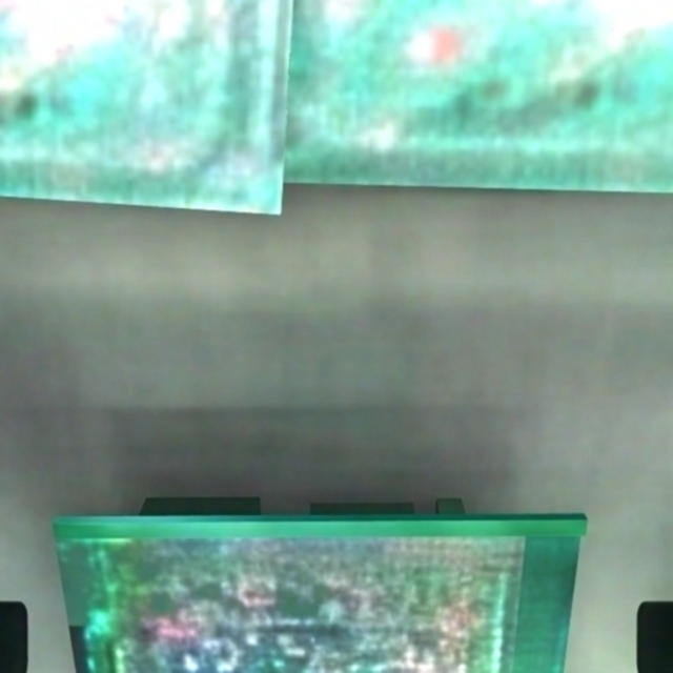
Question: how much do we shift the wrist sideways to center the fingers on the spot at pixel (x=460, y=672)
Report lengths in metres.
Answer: 0.018 metres right

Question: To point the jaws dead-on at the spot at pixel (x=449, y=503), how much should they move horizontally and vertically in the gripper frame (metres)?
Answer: 0.019 metres right, 0.013 metres up

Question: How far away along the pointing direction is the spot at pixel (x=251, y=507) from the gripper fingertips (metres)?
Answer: 0.016 metres

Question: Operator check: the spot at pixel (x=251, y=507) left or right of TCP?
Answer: left

